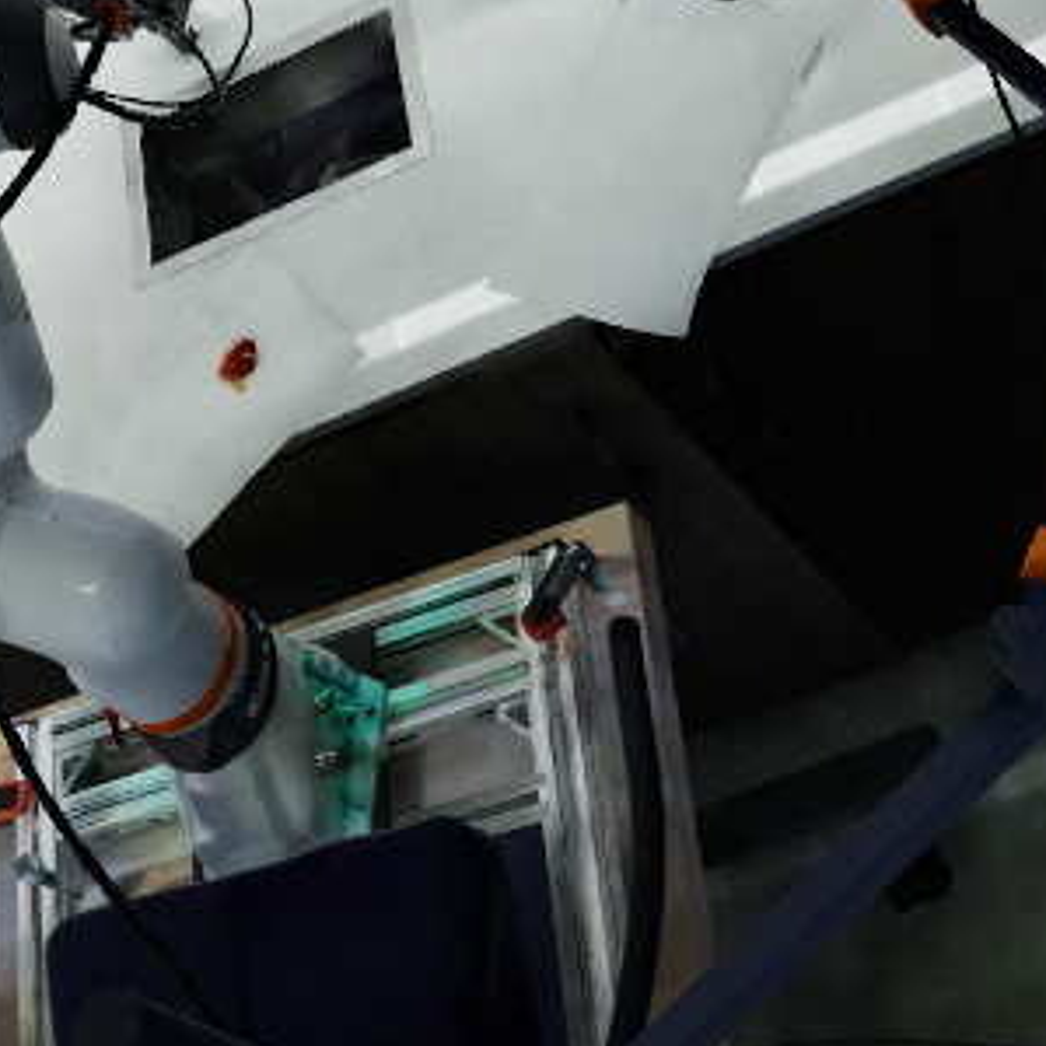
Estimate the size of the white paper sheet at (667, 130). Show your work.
Real size: about 27.9 cm
Edges: (584, 315), (727, 0)
Apparent size = sqrt((727 - 584)^2 + (315 - 0)^2) = 346 px
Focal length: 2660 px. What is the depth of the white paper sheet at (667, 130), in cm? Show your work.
Depth = focal length * real size / apparent size = 2660 * 27.9 / 346 = 214.5 cm
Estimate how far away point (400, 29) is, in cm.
222.2
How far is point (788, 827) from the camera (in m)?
2.587
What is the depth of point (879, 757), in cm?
257.2
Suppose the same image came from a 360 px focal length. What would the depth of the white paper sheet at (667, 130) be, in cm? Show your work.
Depth = focal length * real size / apparent size = 360 * 27.9 / 346 = 29.0 cm
